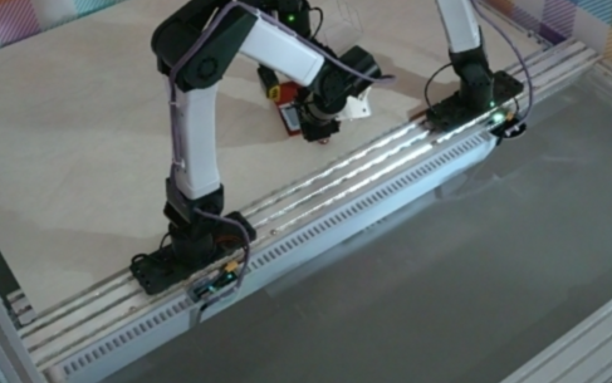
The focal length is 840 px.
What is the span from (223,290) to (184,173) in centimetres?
21.6

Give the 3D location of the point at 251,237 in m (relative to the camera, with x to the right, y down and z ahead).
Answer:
(-0.087, 0.075, 1.378)

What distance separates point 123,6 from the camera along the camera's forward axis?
189.5 cm

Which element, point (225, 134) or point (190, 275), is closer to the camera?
point (190, 275)

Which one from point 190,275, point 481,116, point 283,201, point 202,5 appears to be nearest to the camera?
point 202,5

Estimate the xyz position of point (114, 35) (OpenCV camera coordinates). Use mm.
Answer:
(-410, -336, 1821)

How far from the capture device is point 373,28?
1787 millimetres

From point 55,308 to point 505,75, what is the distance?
0.923 meters

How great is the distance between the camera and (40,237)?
143.9 centimetres

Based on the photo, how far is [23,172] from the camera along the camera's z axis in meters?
1.549

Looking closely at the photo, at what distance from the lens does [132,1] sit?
6.255ft

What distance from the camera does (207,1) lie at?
1125mm

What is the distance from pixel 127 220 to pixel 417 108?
57.8 cm

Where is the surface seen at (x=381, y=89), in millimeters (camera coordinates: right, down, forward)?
(149, -202, 1646)

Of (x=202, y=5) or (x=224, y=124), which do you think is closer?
(x=202, y=5)

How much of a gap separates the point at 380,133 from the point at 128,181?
1.523 feet

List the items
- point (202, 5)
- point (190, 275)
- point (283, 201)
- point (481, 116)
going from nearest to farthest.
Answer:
point (202, 5), point (190, 275), point (283, 201), point (481, 116)

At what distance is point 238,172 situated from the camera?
151.4cm

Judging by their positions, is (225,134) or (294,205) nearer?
(294,205)

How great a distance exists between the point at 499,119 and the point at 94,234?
759mm

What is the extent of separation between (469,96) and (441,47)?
8.98 inches

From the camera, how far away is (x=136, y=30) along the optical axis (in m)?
1.829

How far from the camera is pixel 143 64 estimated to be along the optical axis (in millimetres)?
1746
